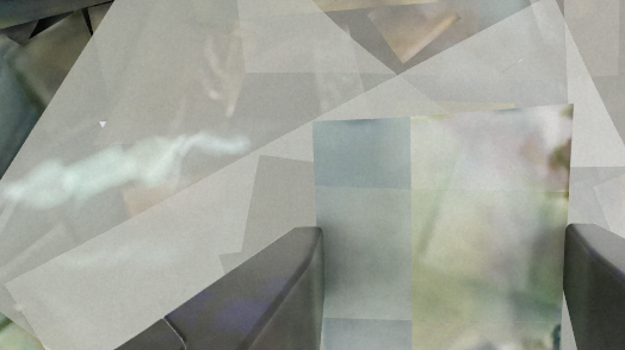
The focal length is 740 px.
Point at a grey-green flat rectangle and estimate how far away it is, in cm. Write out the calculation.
Position in the image: (457, 261)
Edges: (324, 261), (563, 251)
Apparent size = sqrt((563 - 324)^2 + (261 - 251)^2) = 239 px
Actual size ≈ 3.5 cm
Depth = focal length * actual size / apparent size = 740 * 3.5 / 239 = 10.8 cm
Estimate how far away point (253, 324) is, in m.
0.072
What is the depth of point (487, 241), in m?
0.108
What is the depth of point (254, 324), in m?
0.072
